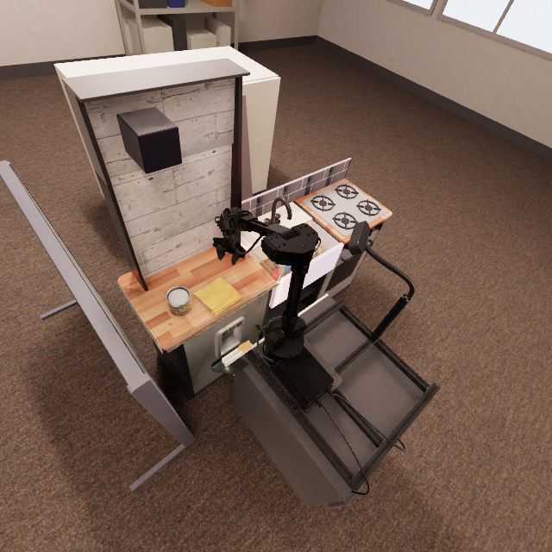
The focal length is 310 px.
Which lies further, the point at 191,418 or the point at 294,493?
the point at 191,418

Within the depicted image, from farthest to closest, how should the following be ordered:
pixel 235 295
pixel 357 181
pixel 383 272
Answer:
pixel 357 181 → pixel 383 272 → pixel 235 295

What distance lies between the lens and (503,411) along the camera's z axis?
1383 mm

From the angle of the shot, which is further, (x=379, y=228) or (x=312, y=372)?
(x=379, y=228)

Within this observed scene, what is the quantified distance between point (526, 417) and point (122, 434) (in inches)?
66.79

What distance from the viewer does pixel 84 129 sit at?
0.576 meters

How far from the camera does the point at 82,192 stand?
1.890m

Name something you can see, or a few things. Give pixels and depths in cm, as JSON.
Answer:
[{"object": "yellow napkin", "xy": [219, 302], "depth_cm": 90.5}]

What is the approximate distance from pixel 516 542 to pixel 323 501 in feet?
2.745

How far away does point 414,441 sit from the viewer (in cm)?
125.5

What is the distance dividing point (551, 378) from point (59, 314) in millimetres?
2345

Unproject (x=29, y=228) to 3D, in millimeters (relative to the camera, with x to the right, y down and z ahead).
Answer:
(-1319, -252, 1663)

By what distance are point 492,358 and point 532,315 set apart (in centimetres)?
47.1

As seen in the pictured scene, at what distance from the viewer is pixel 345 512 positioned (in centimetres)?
107.7

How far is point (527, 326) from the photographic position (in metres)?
1.708

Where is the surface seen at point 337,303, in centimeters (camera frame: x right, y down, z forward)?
(19.3, 8.5, 97.3)

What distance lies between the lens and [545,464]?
4.157 feet

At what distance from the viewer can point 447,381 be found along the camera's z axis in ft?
4.715
